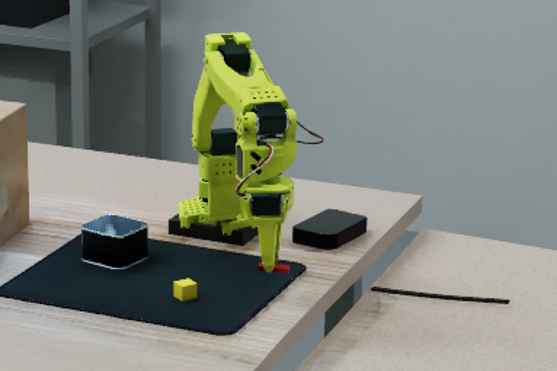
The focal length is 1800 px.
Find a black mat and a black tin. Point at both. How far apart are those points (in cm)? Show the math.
Black mat: pixel (122, 293), depth ≈ 200.8 cm
Black tin: pixel (99, 239), depth ≈ 206.9 cm
Difference across the image ≈ 7.1 cm
Depth difference = 206.9 - 200.8 = 6.1 cm
Straight-line distance = √(difference across the image² + depth difference²) = √(7.1² + 6.1²) = 9.4 cm
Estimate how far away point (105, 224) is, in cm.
212.6
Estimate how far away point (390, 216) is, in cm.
229.2
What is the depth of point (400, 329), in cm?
205.9
